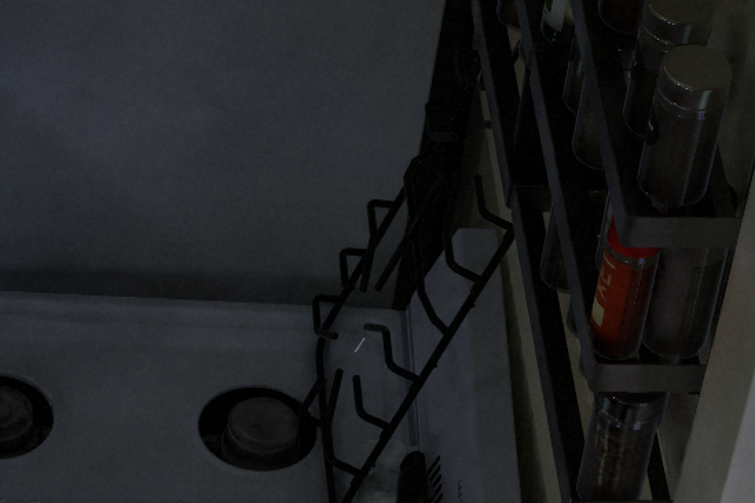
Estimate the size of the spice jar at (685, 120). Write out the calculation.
True size ≈ 10.2 cm
Edge pixels: (668, 205), (701, 45)
Size in pixels = sqrt((701 - 668)^2 + (205 - 45)^2) = 163 px
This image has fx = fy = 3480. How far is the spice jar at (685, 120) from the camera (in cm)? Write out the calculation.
Distance from the camera = focal length * true size / size in pixels = 3480 * 10.2 / 163 = 217.8 cm
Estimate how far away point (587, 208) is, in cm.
230.4
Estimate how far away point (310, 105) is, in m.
2.99
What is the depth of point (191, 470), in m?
2.97
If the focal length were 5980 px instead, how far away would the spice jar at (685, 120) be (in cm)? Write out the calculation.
Distance from the camera = focal length * true size / size in pixels = 5980 * 10.2 / 163 = 374.2 cm
